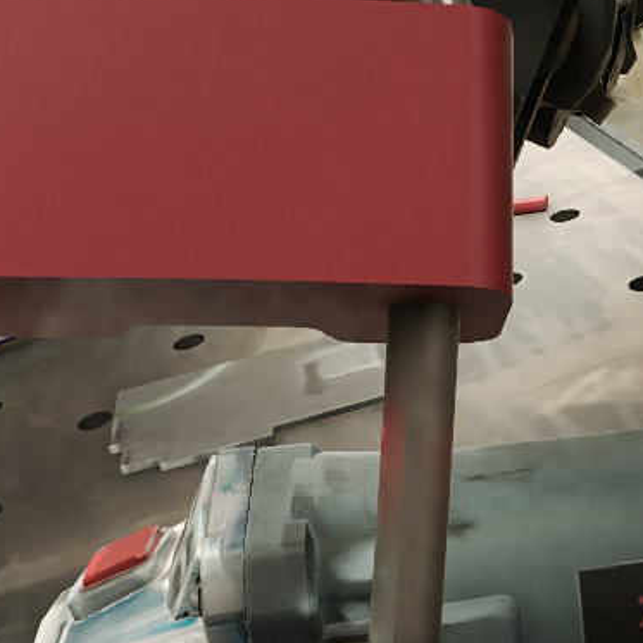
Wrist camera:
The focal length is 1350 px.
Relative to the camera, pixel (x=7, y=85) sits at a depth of 0.101 m.
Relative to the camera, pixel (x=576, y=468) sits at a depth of 0.321 m.
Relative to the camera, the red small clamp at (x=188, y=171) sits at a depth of 0.099 m.
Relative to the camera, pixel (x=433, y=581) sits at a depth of 0.104 m.
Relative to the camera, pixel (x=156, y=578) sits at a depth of 0.349 m.
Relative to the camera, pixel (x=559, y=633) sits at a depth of 0.311 m.
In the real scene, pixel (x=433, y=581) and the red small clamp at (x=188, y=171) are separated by 0.036 m, point to point.
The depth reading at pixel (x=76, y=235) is 0.099 m.
